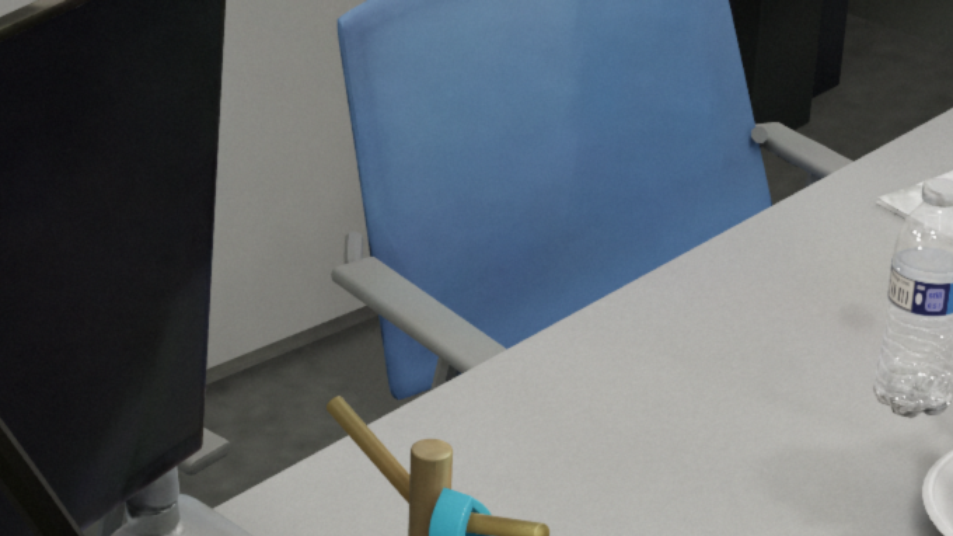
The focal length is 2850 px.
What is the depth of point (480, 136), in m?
2.721
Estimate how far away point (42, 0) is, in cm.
158.6
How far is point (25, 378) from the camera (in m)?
1.691
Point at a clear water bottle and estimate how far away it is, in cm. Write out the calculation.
Pixel: (935, 310)
Opposite edges: (910, 418), (936, 206)
Size in the image = √((936 − 910)² + (418 − 206)²) = 214 px
True size ≈ 17.9 cm
Distance = focal length × true size ÷ size in the image = 2850 × 17.9 ÷ 214 = 238.4 cm
